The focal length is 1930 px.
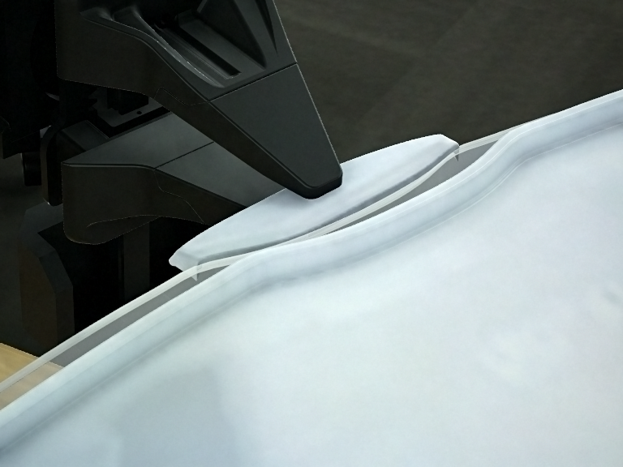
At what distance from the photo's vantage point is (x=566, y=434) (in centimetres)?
37.9

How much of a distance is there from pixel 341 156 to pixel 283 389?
6.469 ft

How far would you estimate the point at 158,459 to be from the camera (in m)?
0.37

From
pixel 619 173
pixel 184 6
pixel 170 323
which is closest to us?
pixel 170 323

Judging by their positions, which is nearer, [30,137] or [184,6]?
[184,6]

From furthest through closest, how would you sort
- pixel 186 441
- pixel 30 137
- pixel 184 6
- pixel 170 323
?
pixel 30 137
pixel 184 6
pixel 170 323
pixel 186 441

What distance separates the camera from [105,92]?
0.53m

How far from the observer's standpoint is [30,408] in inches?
14.73

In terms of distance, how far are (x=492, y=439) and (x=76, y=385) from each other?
8.3 cm

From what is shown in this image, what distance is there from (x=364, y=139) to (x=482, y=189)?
1.95 metres

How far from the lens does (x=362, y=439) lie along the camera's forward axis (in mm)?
377

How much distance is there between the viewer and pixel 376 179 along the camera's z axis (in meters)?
0.46

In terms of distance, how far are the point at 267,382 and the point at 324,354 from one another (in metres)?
0.01

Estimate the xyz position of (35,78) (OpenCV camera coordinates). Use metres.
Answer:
(-0.074, -0.042, 0.517)

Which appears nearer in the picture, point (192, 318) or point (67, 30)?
point (192, 318)

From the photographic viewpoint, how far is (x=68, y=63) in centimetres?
47.5

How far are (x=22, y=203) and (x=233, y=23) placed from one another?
180.4 cm

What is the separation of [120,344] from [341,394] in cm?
4.6

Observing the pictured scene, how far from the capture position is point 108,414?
381 millimetres

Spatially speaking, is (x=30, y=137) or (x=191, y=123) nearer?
(x=191, y=123)

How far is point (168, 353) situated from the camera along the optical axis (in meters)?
0.40

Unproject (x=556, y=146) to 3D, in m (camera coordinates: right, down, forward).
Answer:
(0.059, -0.021, 0.463)

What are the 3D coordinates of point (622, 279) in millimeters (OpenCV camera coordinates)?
(68, 10, 421)
